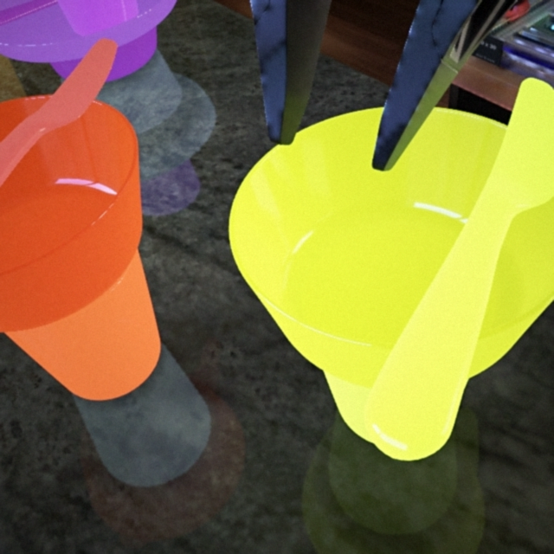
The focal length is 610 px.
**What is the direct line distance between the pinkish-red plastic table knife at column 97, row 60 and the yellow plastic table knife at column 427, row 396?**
24.1 cm or so.

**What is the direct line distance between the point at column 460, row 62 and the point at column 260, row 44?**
6.0 cm or so.

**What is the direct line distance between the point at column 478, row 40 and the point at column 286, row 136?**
6.4 cm or so.

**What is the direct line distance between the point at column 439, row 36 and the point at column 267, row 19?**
5.1 cm or so.

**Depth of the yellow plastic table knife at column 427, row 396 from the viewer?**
The yellow plastic table knife at column 427, row 396 sits about 15.4 cm away.

